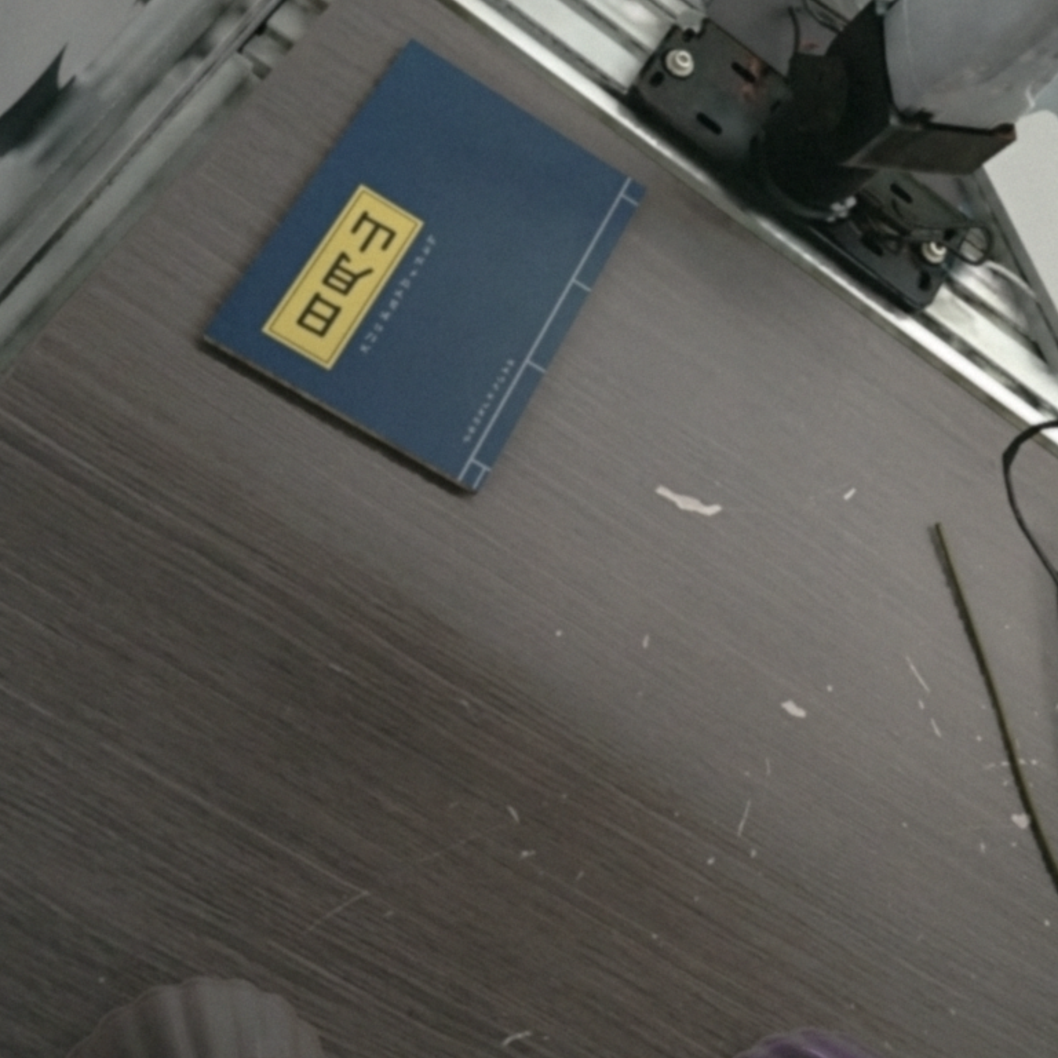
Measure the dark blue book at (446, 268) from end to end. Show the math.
Real size ≈ 13.8 cm
Edges: (306, 188), (564, 336)
Size in pixels = √((564 - 306)² + (336 - 188)²) = 297 px
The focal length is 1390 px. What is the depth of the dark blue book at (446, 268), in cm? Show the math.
Distance from the camera = focal length × real size / size in pixels = 1390 × 13.8 / 297 = 64.6 cm
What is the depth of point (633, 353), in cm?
69.5
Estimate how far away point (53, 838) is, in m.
0.536
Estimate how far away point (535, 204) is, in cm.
68.7
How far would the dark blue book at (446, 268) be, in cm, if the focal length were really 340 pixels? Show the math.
Distance from the camera = focal length × real size / size in pixels = 340 × 13.8 / 297 = 15.8 cm
